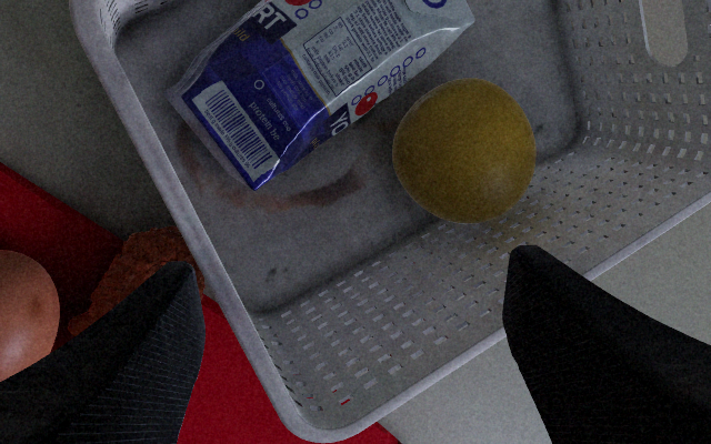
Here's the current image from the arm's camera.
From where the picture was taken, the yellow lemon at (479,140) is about 20 centimetres away.
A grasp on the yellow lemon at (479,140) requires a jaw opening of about 6 centimetres.
